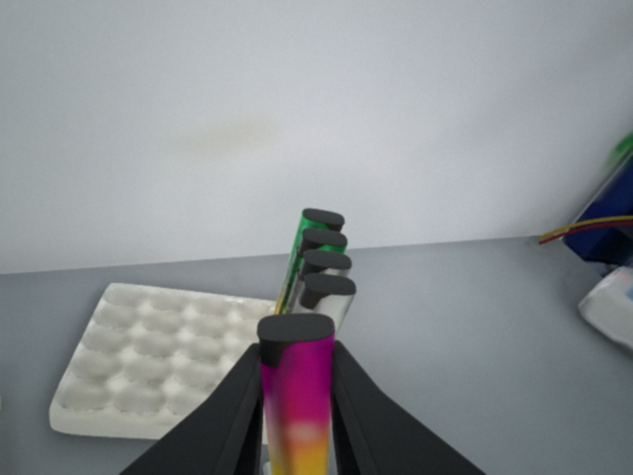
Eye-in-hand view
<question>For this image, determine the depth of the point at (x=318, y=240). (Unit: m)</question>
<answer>~0.165 metres</answer>
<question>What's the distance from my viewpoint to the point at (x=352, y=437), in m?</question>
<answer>~0.075 metres</answer>
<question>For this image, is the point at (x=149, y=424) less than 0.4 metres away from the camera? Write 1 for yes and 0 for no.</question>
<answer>1</answer>
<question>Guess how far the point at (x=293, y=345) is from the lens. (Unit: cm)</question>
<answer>~9.9 centimetres</answer>
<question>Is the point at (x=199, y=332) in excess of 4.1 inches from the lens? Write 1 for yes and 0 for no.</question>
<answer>1</answer>
